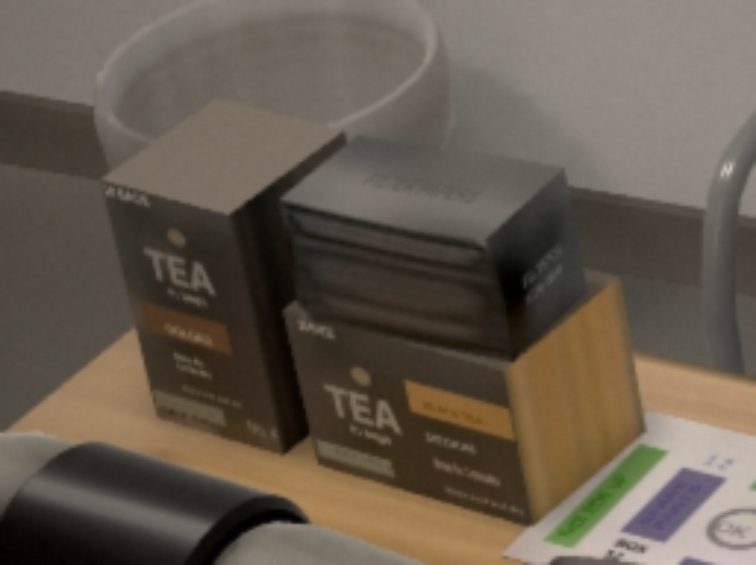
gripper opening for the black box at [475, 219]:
0.3ft.
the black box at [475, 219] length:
0.5ft.
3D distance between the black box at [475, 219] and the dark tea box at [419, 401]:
0.4ft.
